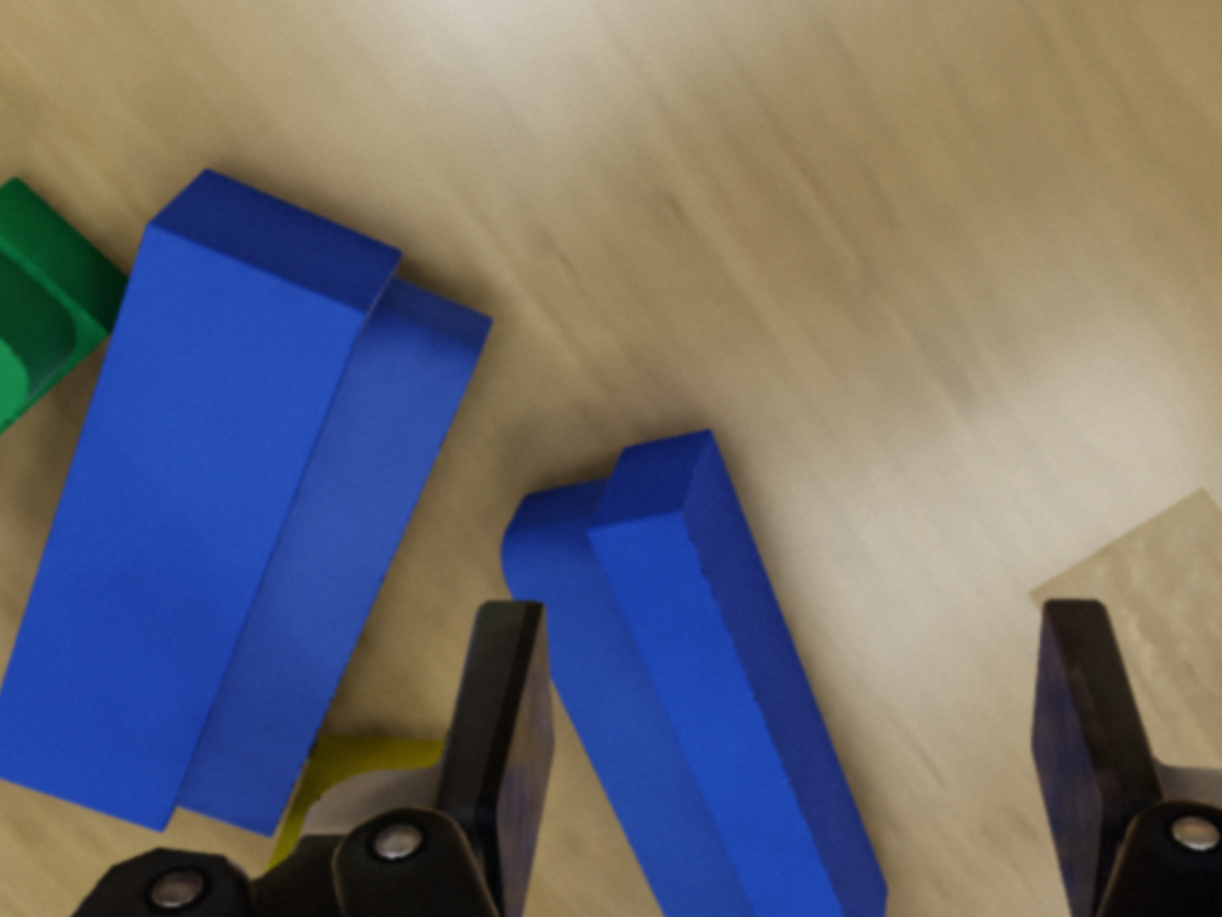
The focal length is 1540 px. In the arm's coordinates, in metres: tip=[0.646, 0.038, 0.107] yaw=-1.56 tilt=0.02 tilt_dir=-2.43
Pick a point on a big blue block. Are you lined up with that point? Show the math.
Big blue block: at (245, 512)
Spot straight below the gripper: (783, 290)
Offset right in the picture: about -0.097 m
Offset up in the picture: about -0.031 m
Picture right, in the arm's axes = (cos(yaw), sin(yaw)) = (cos(-1.56), sin(-1.56)) = (0.011, -1.000)
Picture up, in the arm's axes = (-sin(yaw), cos(yaw)) = (1.000, 0.011)
Move = offset right * picture right + offset up * picture up = -0.097 * (0.011, -1.000) + (-0.031) * (1.000, 0.011) = (-0.032, 0.097) m
New position = tip + move = (0.646, 0.038) + (-0.032, 0.097) = (0.614, 0.135) m
Length of the move = sqrt((-0.032)^2 + 0.097^2) = 0.102 m
Lined up (within 0.02 m)? 0.102 >= 0.02, so no
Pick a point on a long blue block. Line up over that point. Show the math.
Long blue block: at (648, 536)
Spot straight below the gripper: (783, 290)
Offset right in the picture: about -0.024 m
Offset up in the picture: about -0.035 m
Picture right, in the arm's axes = (cos(yaw), sin(yaw)) = (cos(-1.56), sin(-1.56)) = (0.011, -1.000)
Picture up, in the arm's axes = (-sin(yaw), cos(yaw)) = (1.000, 0.011)
Move = offset right * picture right + offset up * picture up = -0.024 * (0.011, -1.000) + (-0.035) * (1.000, 0.011) = (-0.035, 0.024) m
New position = tip + move = (0.646, 0.038) + (-0.035, 0.024) = (0.611, 0.062) m
Length of the move = sqrt((-0.035)^2 + 0.024^2) = 0.042 m
Lined up already (within 0.02 m)? 0.042 >= 0.02, so no
